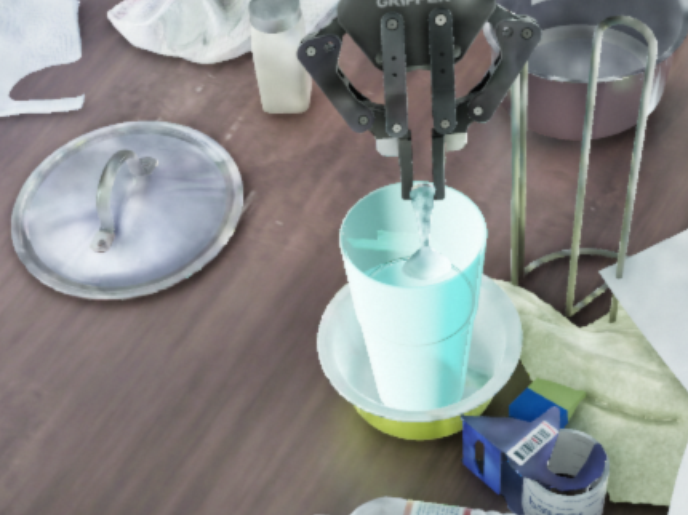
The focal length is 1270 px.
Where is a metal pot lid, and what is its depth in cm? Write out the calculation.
Position in the image: (132, 235)
Opposite edges: (14, 248), (239, 173)
Size in the image = sqrt((239 - 14)**2 + (248 - 173)**2) = 237 px
Physical size ~ 19.4 cm
Distance = focal length * physical size / size in the image = 1270 * 19.4 / 237 = 104.0 cm
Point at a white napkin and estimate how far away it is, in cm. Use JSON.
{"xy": [16, 48], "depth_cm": 119.0}
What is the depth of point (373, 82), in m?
1.093
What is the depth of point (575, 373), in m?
0.835
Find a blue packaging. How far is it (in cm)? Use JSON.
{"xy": [527, 463], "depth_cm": 78.4}
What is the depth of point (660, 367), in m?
0.815
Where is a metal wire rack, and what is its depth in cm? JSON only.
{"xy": [517, 114], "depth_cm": 78.9}
